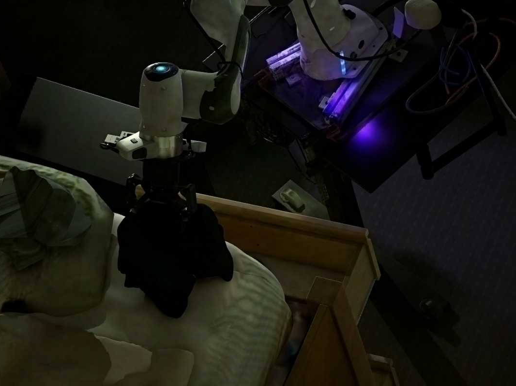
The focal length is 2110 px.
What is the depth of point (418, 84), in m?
5.103
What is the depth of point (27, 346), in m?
4.313
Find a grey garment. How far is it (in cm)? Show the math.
Pixel: (19, 233)
Edges: (3, 252), (62, 185)
Apparent span = sqrt((62 - 3)^2 + (252 - 185)^2) = 89 px
Physical span ≈ 19.2 cm
Depth = focal length * physical span / apparent span = 2110 * 19.2 / 89 = 455.2 cm
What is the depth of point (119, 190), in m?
5.503
